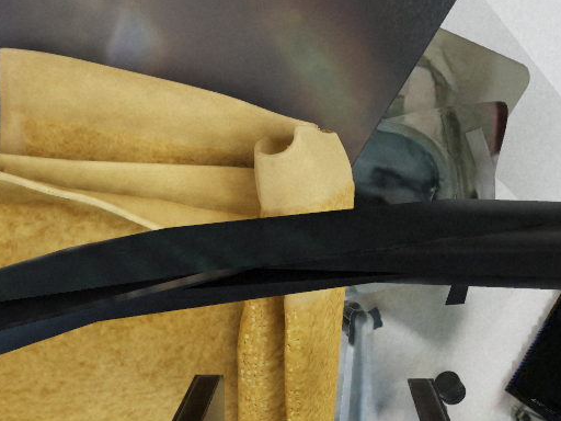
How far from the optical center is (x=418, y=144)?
548mm

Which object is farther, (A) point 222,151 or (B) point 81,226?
(A) point 222,151

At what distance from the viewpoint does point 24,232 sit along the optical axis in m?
0.146

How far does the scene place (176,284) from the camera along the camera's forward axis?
0.026 meters

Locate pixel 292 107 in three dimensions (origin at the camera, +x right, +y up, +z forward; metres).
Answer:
(0.004, 0.037, 0.189)

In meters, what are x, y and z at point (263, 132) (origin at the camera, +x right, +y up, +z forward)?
(-0.005, 0.025, 0.167)

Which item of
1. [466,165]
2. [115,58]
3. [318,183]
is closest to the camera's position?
[318,183]

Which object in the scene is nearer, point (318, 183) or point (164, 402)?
point (318, 183)

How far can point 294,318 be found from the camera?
146mm

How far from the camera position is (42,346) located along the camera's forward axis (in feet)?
0.484

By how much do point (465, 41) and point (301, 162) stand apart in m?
0.687

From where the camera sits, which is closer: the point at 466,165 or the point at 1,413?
the point at 1,413

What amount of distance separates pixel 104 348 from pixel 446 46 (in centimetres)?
68.9

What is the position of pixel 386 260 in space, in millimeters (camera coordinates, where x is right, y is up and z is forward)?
(5, -2, 26)

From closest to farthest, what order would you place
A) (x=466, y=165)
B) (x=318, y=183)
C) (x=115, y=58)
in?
(x=318, y=183)
(x=115, y=58)
(x=466, y=165)

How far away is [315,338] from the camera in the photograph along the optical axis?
157 millimetres

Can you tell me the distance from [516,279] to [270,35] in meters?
0.166

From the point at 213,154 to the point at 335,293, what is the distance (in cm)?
6.0

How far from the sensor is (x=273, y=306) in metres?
0.163

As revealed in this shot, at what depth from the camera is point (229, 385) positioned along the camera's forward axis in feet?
0.577

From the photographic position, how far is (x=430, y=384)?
13.2 cm

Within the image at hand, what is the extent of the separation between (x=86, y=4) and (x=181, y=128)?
4.4 centimetres
